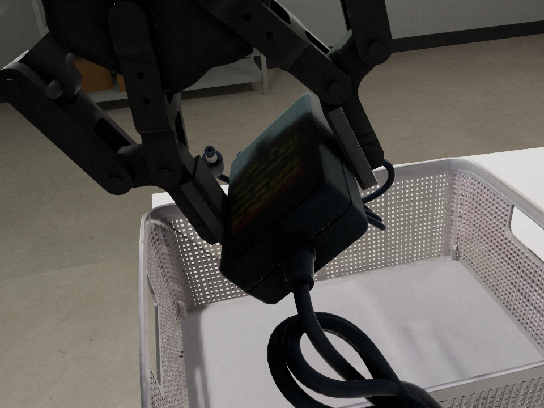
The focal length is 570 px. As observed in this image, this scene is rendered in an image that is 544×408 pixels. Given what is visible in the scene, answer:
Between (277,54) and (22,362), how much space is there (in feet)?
5.58

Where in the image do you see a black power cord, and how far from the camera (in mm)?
(290,232), 186 mm

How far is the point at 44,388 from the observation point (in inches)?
61.08

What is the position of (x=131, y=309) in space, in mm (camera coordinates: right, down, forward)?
(-446, 335, 1816)

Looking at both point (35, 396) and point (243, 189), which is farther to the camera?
point (35, 396)

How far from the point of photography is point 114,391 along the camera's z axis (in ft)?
4.99

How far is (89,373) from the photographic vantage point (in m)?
1.59

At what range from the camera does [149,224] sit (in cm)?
54.8

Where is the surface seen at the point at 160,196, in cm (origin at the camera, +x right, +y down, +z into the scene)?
(-16.7, -1.1, 85.3)

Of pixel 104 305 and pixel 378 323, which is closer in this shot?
pixel 378 323

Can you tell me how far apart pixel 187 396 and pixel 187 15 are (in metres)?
0.40

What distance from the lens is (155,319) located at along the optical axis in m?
0.48

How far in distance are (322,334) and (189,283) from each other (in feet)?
1.43

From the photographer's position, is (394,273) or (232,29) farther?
(394,273)

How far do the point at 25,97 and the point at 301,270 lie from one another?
112 millimetres

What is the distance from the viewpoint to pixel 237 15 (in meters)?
0.18

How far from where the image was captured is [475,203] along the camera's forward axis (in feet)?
1.99

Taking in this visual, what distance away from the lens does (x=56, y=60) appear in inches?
7.81
